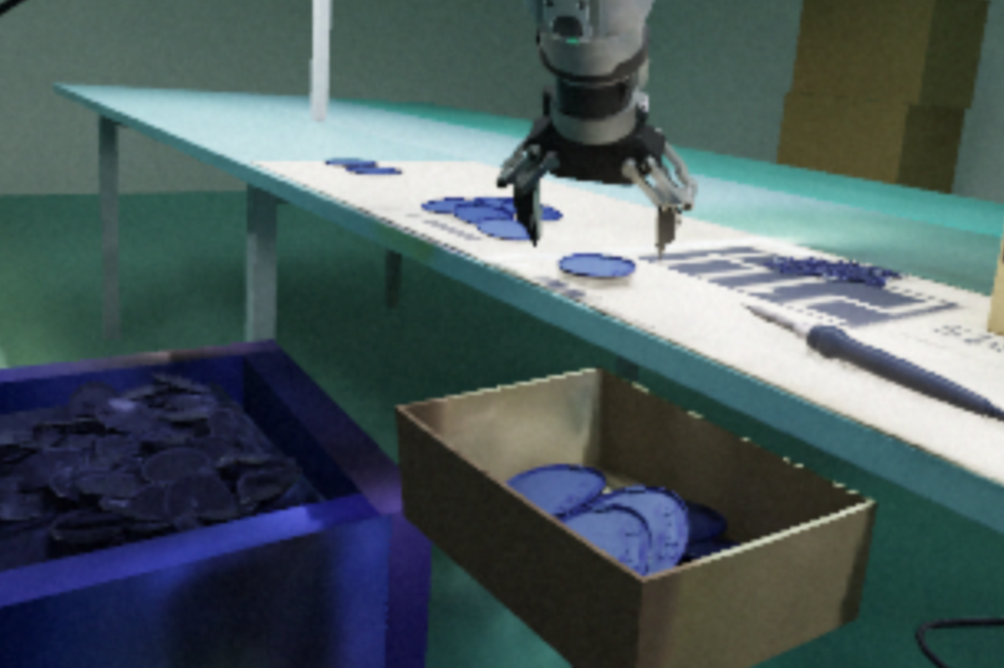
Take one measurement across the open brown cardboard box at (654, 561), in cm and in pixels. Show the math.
True size ≈ 25.3 cm
Edge pixels: (398, 435), (810, 638)
Apparent size = √((810 − 398)² + (638 − 435)²) = 459 px
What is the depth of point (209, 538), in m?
0.862
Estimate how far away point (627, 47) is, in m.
0.504
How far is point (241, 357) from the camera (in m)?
1.367
